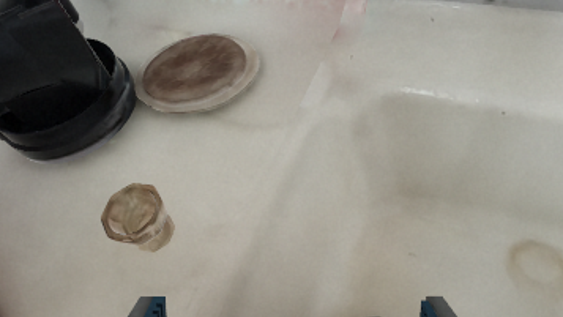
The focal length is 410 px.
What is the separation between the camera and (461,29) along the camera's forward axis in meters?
0.293

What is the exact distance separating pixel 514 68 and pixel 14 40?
0.320 m

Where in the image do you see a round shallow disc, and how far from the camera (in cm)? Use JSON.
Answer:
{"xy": [160, 81], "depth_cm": 30.9}

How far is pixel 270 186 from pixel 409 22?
16.7 cm

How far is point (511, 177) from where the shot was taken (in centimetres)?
28.1

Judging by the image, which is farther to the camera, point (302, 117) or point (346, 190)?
point (346, 190)

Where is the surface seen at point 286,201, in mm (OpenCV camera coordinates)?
(3, 26, 253)

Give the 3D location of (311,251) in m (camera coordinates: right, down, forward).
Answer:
(0.020, 0.062, 0.274)

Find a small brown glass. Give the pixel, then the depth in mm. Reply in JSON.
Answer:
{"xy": [122, 221], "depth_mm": 238}

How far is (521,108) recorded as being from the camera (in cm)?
25.4

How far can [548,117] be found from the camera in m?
0.249

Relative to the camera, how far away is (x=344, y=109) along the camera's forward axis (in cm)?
30.3

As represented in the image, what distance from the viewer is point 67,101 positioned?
28.5 centimetres

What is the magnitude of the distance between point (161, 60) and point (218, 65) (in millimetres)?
51

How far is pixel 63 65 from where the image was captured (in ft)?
0.879

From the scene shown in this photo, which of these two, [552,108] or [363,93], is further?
[363,93]

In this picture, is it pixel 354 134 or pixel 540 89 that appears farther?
pixel 354 134

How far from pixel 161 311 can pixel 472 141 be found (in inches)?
9.01

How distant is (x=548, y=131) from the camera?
0.253 meters
